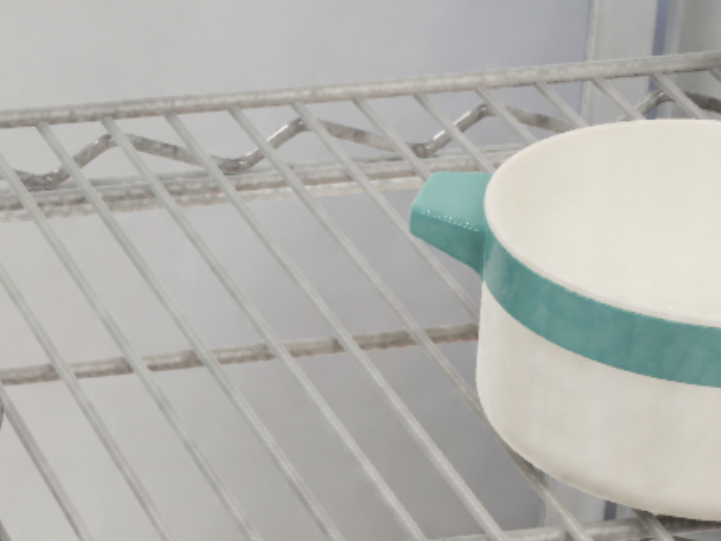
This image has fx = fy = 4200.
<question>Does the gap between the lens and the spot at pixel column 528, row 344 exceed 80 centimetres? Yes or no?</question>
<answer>yes</answer>
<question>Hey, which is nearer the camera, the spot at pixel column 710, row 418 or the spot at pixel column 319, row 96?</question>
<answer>spot at pixel column 710, row 418</answer>
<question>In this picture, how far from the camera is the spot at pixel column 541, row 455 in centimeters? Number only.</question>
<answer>105.7</answer>
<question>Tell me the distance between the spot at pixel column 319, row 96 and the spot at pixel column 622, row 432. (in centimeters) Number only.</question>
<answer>27.2</answer>
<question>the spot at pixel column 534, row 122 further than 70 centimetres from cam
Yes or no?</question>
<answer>yes</answer>
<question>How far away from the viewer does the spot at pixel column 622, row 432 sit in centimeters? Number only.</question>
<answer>103.8</answer>
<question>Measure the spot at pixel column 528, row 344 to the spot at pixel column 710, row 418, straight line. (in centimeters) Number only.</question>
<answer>5.1</answer>
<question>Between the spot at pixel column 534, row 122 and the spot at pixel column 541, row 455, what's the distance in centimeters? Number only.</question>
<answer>27.0</answer>
